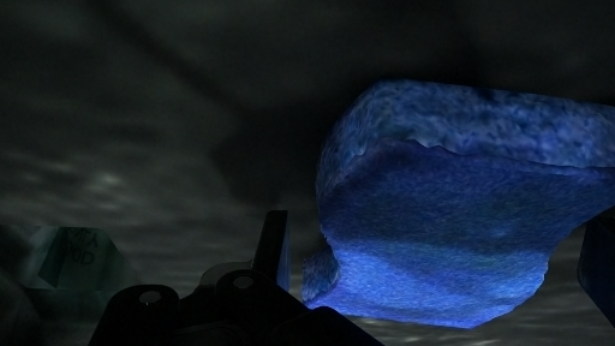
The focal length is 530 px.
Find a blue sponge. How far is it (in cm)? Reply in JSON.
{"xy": [503, 166], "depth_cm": 10.9}
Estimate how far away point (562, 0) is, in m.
0.098
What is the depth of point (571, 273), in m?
0.208
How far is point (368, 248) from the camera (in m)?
0.146
